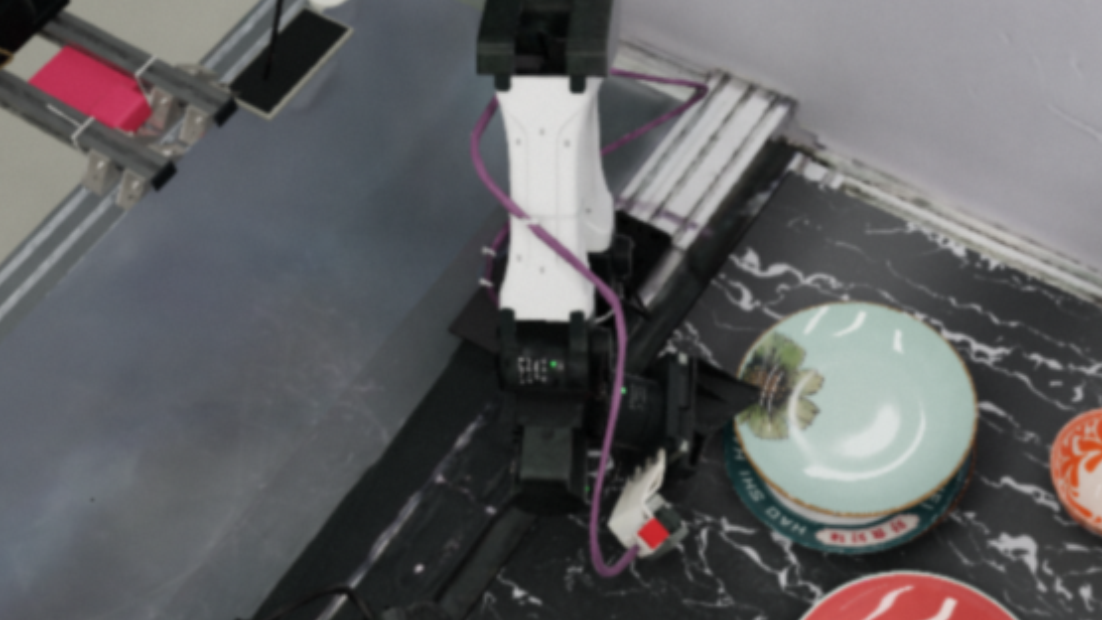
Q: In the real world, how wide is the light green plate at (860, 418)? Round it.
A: Close to 0.2 meters.
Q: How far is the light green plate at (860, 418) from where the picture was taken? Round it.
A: 1.2 meters or so.
